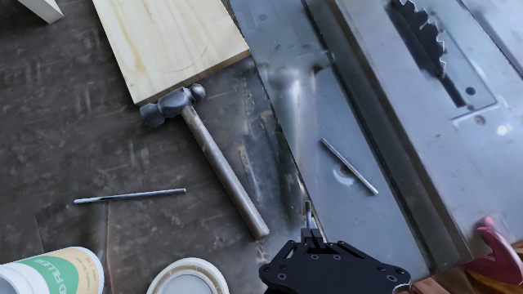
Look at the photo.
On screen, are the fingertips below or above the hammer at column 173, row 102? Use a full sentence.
The fingertips appear below the hammer at column 173, row 102 in the picture.

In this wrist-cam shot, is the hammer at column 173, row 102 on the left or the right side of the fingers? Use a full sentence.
With respect to the fingers, the hammer at column 173, row 102 is located on the left.

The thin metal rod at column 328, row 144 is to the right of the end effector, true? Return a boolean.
true

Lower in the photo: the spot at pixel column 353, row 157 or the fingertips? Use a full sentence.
The fingertips are lower in the photo.

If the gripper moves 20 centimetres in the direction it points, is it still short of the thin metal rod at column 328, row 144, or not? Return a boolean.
false

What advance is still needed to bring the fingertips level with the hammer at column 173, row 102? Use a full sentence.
Projected onto the approach axis, the distance from the fingertips to the hammer at column 173, row 102 comes to 9.4 centimetres.

